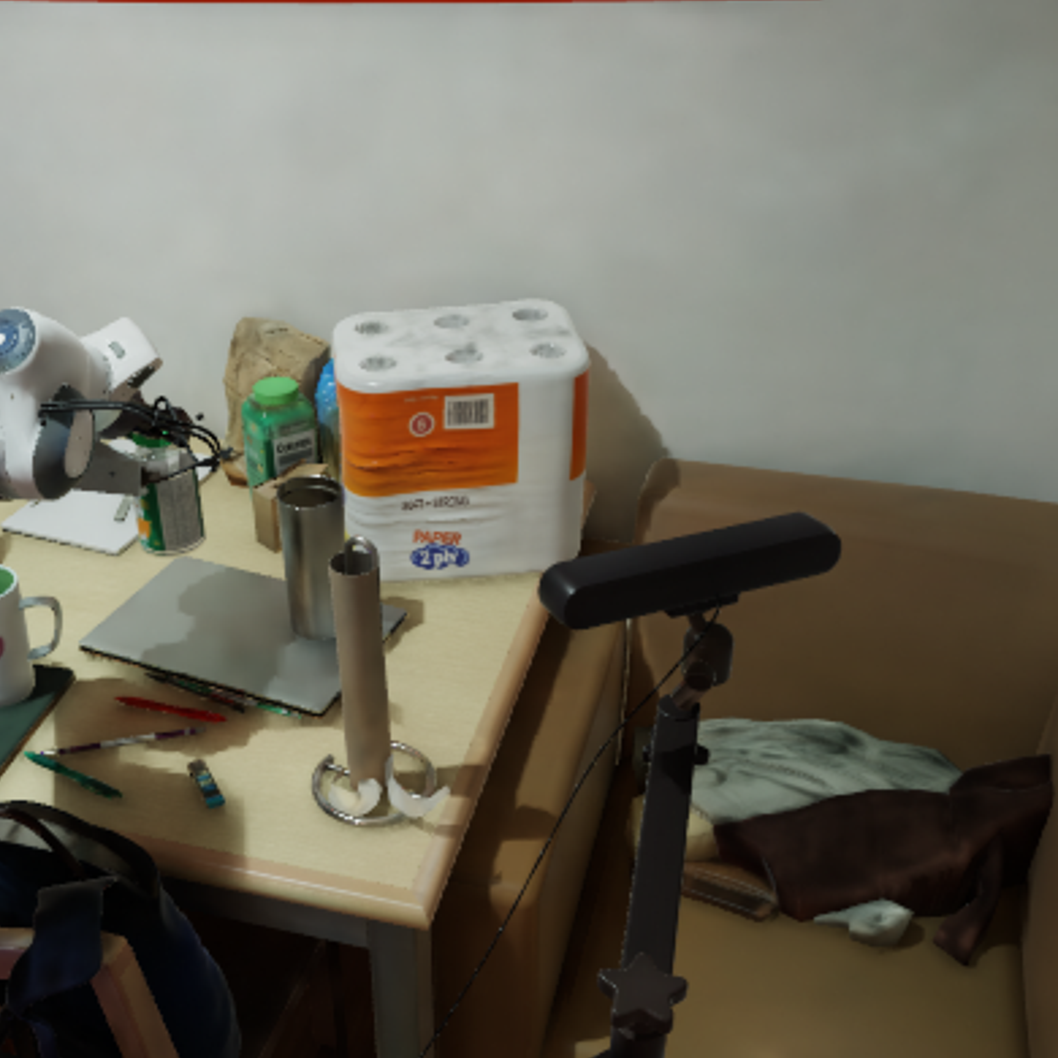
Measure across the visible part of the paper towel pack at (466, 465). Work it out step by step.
Physical size ~ 36.9 cm
Opposite edges: (457, 306), (474, 577)
Size in the image = sqrt((474 - 457)**2 + (577 - 306)**2) = 272 px
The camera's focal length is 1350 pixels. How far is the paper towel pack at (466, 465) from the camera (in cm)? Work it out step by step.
Distance from the camera = focal length * physical size / size in the image = 1350 * 36.9 / 272 = 183.1 cm
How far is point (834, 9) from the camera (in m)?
1.608
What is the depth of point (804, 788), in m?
1.739
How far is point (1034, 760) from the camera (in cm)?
170.7
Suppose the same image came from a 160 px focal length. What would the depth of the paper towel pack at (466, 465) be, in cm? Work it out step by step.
Distance from the camera = focal length * physical size / size in the image = 160 * 36.9 / 272 = 21.7 cm
